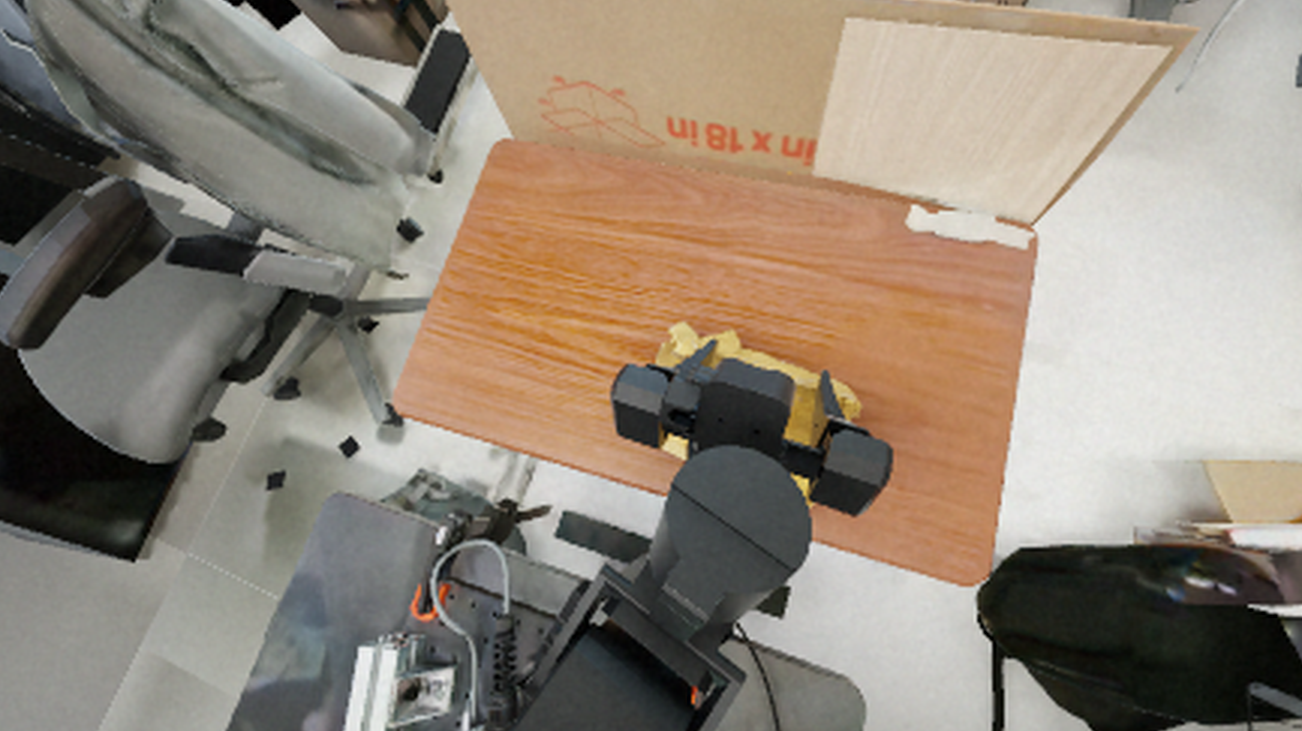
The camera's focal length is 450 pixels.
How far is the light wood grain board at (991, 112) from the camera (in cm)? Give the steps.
True size ≈ 15.3 cm
Edges: (983, 213), (999, 33)
Size in the image = sqrt((999 - 983)^2 + (213 - 33)^2) = 181 px
Distance from the camera = focal length * true size / size in the image = 450 * 15.3 / 181 = 38.0 cm
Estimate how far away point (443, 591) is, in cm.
45.0
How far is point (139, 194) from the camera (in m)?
0.591
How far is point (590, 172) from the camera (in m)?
0.510
